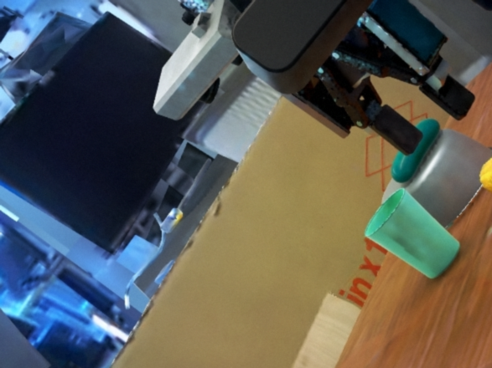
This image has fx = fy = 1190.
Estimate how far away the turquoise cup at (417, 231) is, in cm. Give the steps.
True size: about 4.3 cm
Edges: (398, 256), (431, 215)
Size in pixels = sqrt((431 - 398)^2 + (256 - 215)^2) = 53 px
Distance from the camera = focal length * true size / size in pixels = 1190 * 4.3 / 53 = 96.5 cm
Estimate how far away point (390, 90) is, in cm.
136.3
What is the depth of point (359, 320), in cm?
107.9
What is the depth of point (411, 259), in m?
0.963
